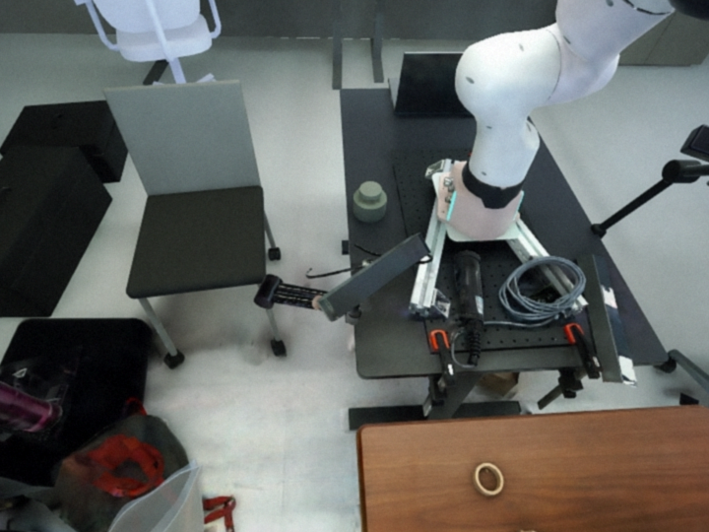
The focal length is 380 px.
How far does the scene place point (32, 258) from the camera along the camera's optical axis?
1439 millimetres

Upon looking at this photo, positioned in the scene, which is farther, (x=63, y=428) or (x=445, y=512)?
(x=63, y=428)

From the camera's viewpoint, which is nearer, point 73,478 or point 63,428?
point 73,478

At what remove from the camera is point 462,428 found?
0.608 metres

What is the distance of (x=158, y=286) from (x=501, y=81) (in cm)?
103.2

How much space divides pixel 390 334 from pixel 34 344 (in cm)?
134.0

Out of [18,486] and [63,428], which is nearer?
[18,486]

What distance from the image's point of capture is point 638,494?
1.832 feet

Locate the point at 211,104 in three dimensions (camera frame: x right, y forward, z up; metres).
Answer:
(-0.449, 1.178, 0.505)

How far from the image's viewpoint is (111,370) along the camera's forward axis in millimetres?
1282

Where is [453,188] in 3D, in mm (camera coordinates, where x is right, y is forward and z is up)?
(214, 813, 167)

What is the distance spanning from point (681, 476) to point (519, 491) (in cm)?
25.5

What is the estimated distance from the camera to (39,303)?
147.0 centimetres

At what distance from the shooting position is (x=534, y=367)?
0.704m

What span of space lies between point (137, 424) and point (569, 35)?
1.427 m

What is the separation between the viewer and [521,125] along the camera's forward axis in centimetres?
60.3

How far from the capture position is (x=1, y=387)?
29.23 inches
